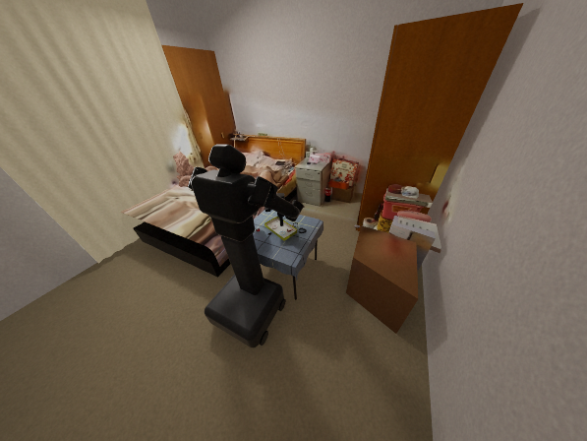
Comparing how far the pink storage box at x=387, y=208 and the big brown box at x=388, y=289 are from the camera, the farther is the pink storage box.
The Euclidean distance from point x=249, y=227 to the shallow rectangular box at x=277, y=220 measures 2.2 ft.
Straight-line distance, the pink storage box at x=387, y=208 to the white carton at x=430, y=225: 1.3 ft.
